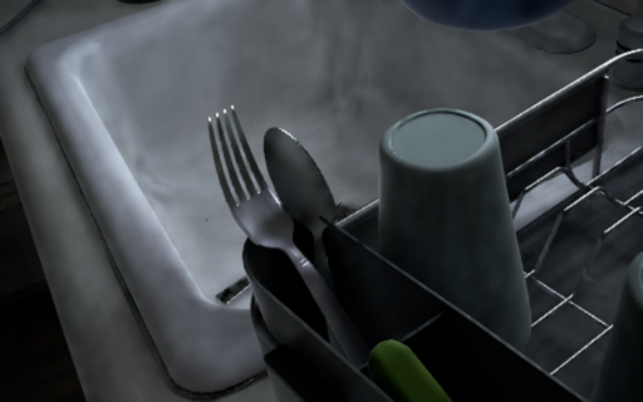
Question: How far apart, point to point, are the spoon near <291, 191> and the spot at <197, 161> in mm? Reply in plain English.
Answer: Estimated: 682 mm.

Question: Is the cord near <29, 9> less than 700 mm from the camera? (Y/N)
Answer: N

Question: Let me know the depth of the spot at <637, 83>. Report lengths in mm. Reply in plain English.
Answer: I'd estimate 706 mm.

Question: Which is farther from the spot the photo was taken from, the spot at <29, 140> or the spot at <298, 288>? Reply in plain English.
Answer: The spot at <29, 140> is farther.

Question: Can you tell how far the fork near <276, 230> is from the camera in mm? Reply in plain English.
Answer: I'd estimate 398 mm.

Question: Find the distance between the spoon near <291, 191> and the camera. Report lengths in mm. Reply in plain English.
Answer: I'd estimate 404 mm.

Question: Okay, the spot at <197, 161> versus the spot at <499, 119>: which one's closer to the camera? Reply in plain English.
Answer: It looks like the spot at <499, 119> is nearer.

